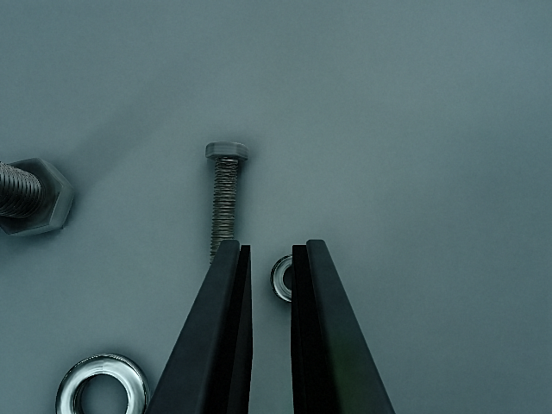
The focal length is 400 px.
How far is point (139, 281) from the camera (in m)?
0.173
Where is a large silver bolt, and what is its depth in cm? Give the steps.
Position in the image: (49, 194)
Endpoints: (37, 158), (37, 233)
Span in pixels = 233 − 158 = 75 px
Real span ≈ 3.2 cm
Distance = focal length × real span / span in pixels = 400 × 3.2 / 75 = 17.1 cm
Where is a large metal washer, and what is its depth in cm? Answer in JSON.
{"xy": [65, 398], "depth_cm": 16.0}
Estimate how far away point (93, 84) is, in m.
0.186
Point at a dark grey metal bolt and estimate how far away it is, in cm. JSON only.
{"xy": [222, 152], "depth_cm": 16.4}
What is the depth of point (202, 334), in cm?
5.7
